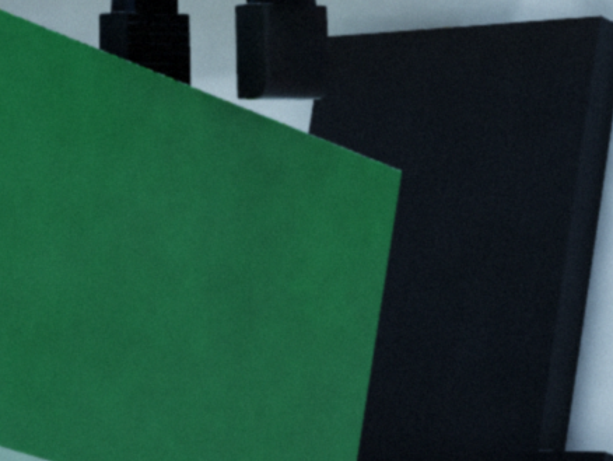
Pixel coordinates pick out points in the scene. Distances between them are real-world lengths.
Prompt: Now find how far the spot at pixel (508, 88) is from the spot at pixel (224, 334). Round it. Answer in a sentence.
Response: The spot at pixel (224, 334) and the spot at pixel (508, 88) are 19 cm apart.

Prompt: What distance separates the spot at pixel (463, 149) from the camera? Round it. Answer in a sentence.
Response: The depth of the spot at pixel (463, 149) is 98 cm.

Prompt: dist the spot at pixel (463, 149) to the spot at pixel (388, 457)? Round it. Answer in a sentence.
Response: The spot at pixel (463, 149) and the spot at pixel (388, 457) sit about 8 cm from each other.

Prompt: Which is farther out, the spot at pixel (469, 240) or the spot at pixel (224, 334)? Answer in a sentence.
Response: Looking at the spot at pixel (469, 240) and the spot at pixel (224, 334), the one further back is the spot at pixel (469, 240).

